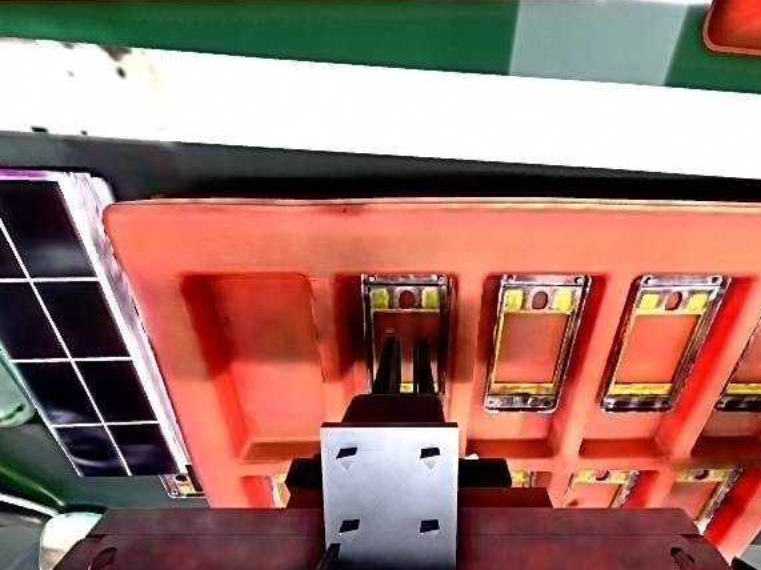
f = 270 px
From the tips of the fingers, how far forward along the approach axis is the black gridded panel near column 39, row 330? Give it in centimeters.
About 3.8 centimeters
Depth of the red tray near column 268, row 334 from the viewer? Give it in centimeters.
About 16.0 centimeters
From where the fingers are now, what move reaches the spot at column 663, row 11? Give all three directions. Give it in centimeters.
14.2 centimeters to the right, 16.4 centimeters up and 10.0 centimeters forward
